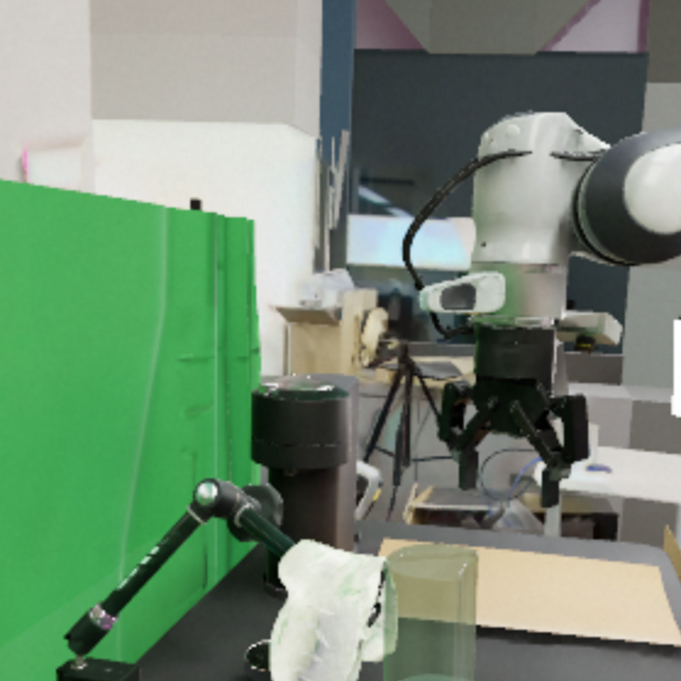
Question: whats closer to the camera the crumpled white cloth near x=330, y=601 or the tan rectangular sheet near x=508, y=577
Answer: The crumpled white cloth is the nearer one.

Question: Camera-to-spot at pixel x=540, y=623 range?
Answer: The spot at pixel x=540, y=623 sits about 1115 mm away.

Question: Compared with the spot at pixel x=3, y=611, is the spot at pixel x=333, y=521 farther from the camera? (yes/no)
Answer: Yes

Question: Check whether the spot at pixel x=67, y=401 lies at a greater depth than the spot at pixel x=635, y=572. (yes/no)
Answer: No

Question: Who's farther from the camera here, the spot at pixel x=621, y=601 or the spot at pixel x=582, y=674?
Answer: The spot at pixel x=621, y=601 is further away.

Question: Estimate the distance that separates the crumpled white cloth near x=330, y=601 and the tan rectangular sheet near x=508, y=577.
Answer: About 547 mm, straight-line.

